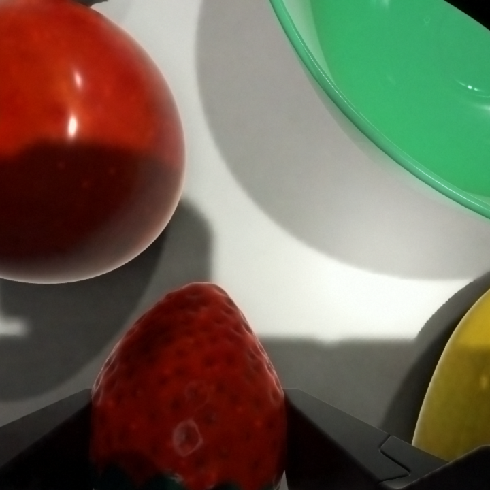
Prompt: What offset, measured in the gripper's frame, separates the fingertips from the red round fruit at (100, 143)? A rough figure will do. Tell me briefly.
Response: Roughly 1 inch left, 2 inches up and 0 inches forward.

